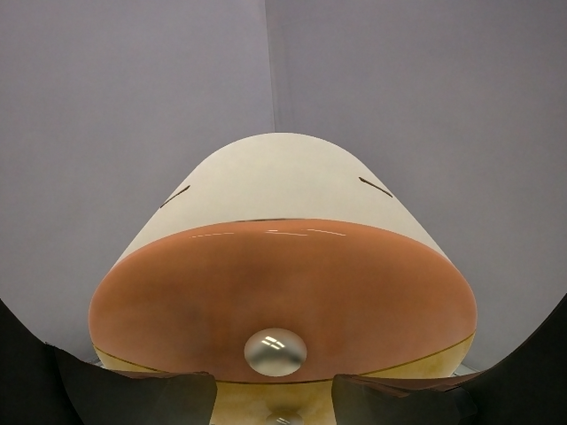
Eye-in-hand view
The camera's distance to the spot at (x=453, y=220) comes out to 23.9 cm.
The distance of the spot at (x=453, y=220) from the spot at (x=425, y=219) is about 3.4 cm.
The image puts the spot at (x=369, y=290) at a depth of 8.2 cm.
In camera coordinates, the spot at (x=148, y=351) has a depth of 9.7 cm.
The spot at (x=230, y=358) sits 9.3 cm from the camera.
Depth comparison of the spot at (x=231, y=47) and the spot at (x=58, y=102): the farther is the spot at (x=231, y=47).
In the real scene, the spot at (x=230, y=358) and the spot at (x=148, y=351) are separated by 4.1 cm, point to point.
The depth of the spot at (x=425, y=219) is 26.5 cm.
